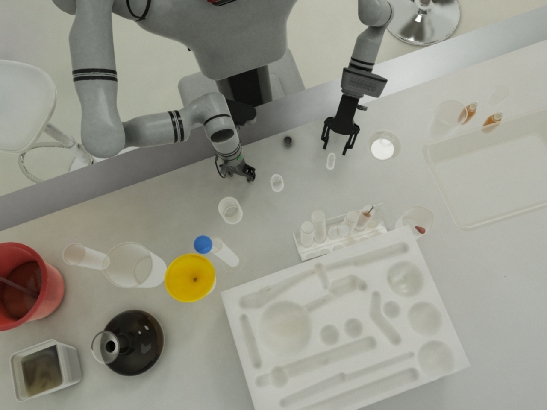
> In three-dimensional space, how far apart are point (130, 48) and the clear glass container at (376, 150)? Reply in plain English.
Straight-line distance, point (130, 48) to the clear glass container at (376, 150): 159.0 centimeters.
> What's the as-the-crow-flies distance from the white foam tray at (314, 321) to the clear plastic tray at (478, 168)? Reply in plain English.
The white foam tray at (314, 321) and the clear plastic tray at (478, 168) are 61.0 centimeters apart.
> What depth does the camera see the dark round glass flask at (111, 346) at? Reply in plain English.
The photo places the dark round glass flask at (111, 346) at a depth of 95.7 centimeters.
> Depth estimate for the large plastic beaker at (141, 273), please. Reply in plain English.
The estimated depth of the large plastic beaker at (141, 273) from the camera is 113.7 centimeters.
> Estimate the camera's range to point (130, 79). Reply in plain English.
From the viewpoint of this photo, point (130, 79) is 215.7 centimeters away.
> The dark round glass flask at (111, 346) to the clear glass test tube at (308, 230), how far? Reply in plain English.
Measured in 3D, the distance from the dark round glass flask at (111, 346) to the clear glass test tube at (308, 230) is 51.6 centimeters.
